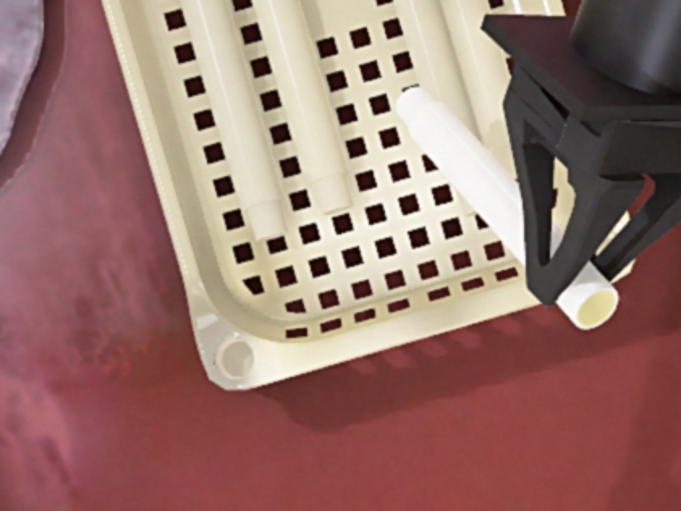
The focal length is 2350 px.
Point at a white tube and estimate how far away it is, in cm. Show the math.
Position in the image: (481, 186)
Endpoints: (455, 187), (491, 155)
Size in the image = √((491 - 455)² + (187 - 155)²) = 48 px
True size ≈ 1.9 cm
Distance from the camera = focal length × true size / size in the image = 2350 × 1.9 / 48 = 93.0 cm
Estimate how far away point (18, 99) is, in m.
1.027
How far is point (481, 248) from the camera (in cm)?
102.6
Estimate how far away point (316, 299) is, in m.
1.027
